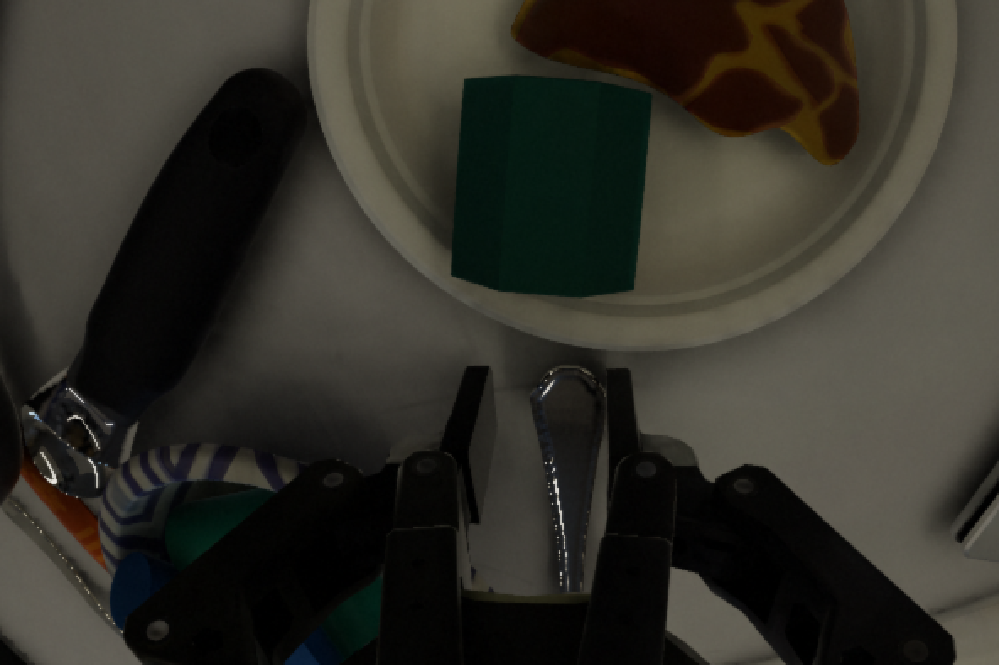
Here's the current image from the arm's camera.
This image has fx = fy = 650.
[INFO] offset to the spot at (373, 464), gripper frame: Left 6 cm, down 4 cm and forward 1 cm.
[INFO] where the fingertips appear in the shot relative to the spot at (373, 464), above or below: Above.
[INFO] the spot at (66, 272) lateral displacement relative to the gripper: Left 16 cm.
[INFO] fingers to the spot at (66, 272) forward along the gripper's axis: 1 cm.
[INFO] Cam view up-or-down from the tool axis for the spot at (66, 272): Up.
